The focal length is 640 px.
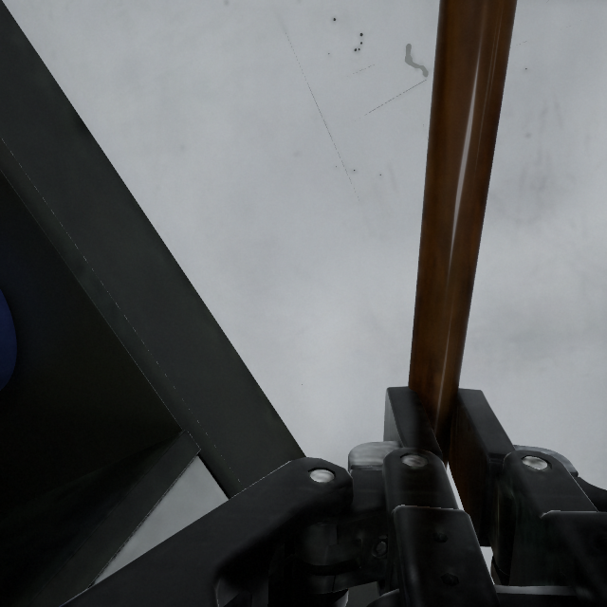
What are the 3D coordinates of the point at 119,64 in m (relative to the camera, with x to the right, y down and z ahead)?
(-0.094, -0.123, 0.329)

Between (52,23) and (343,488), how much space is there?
0.315 m

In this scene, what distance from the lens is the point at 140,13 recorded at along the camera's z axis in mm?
315

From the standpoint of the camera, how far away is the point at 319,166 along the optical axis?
315 mm

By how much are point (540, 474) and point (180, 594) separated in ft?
0.224

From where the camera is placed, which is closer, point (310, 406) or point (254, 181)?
point (254, 181)

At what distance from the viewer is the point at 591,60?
0.259m

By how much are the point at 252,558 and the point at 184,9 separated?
28.0 centimetres

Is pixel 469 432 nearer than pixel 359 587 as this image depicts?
Yes

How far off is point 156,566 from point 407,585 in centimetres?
3.5

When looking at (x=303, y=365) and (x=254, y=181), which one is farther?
(x=303, y=365)

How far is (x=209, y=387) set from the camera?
13.50 inches

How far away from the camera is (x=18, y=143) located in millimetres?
305

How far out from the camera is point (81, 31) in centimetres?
33.0

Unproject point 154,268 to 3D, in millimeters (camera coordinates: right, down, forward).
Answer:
(-81, -19, 347)

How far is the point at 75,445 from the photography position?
0.336 meters

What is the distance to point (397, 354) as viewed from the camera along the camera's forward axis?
1.117 feet
